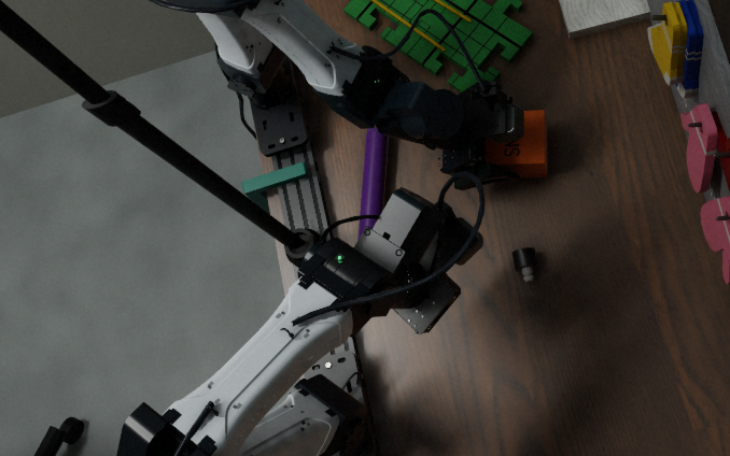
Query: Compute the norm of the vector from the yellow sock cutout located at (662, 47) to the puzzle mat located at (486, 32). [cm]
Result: 33 centimeters
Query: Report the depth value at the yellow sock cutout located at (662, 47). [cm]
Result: 100 centimeters
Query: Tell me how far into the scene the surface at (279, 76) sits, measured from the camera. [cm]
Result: 125 centimeters
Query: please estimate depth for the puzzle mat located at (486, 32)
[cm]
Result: 128 centimeters
